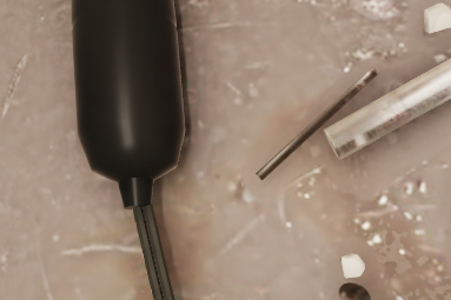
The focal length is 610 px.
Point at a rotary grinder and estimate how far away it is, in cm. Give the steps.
Location: (126, 99)
Edges: (75, 89), (181, 83)
Apparent size = sqrt((181 - 75)^2 + (89 - 83)^2) = 106 px
Actual size: about 2.3 cm
Depth = focal length * actual size / apparent size = 610 * 2.3 / 106 = 13.2 cm
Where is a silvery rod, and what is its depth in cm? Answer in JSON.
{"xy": [345, 132], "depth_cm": 13.6}
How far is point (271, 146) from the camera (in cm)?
14.7
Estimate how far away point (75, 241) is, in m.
0.151
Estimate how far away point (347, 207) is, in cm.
14.3
